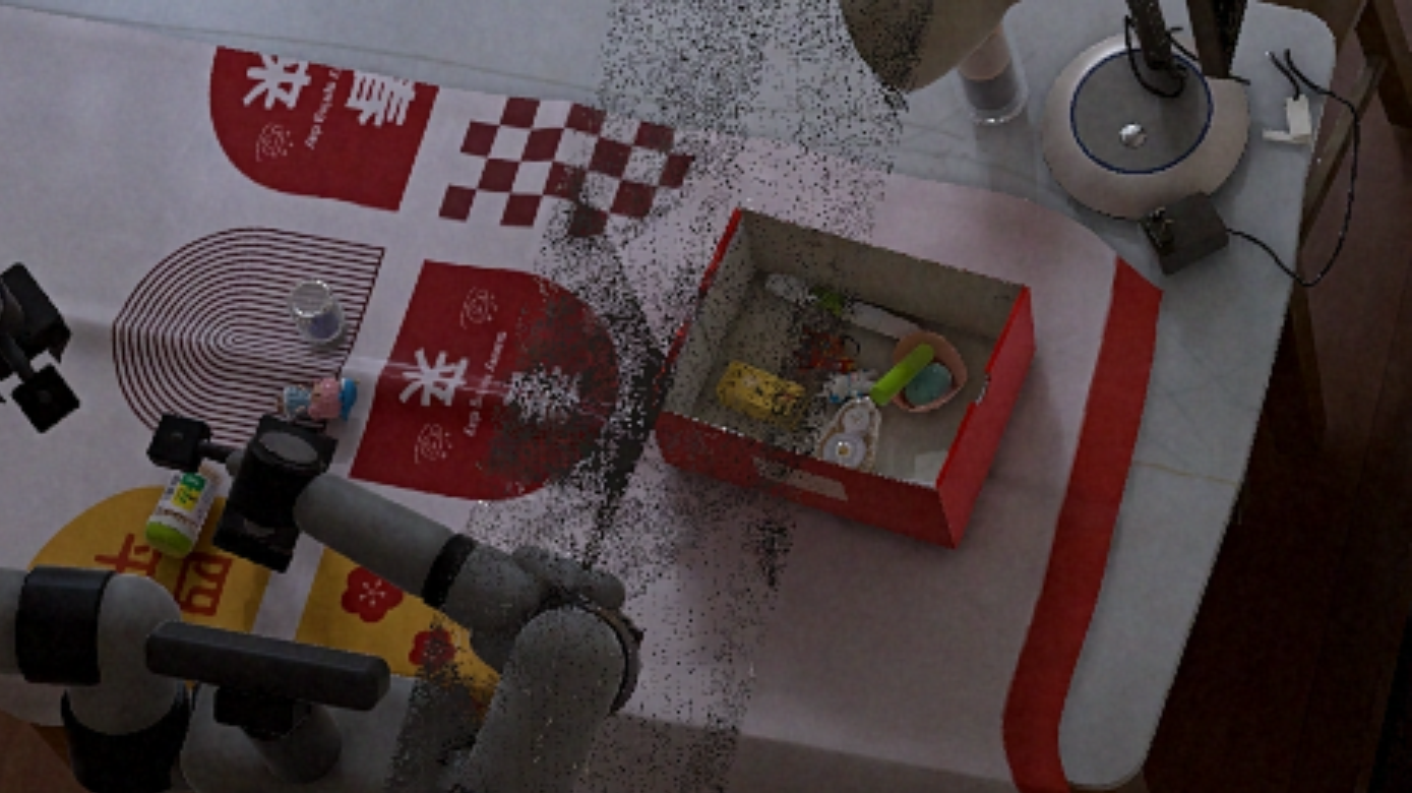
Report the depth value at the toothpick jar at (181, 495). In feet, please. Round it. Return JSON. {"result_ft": 15}
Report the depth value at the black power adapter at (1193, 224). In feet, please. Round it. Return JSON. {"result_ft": 15}
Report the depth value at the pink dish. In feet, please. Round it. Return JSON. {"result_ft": 15}
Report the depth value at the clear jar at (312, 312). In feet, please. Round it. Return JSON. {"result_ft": 15}
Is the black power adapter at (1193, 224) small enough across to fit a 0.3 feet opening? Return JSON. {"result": true}
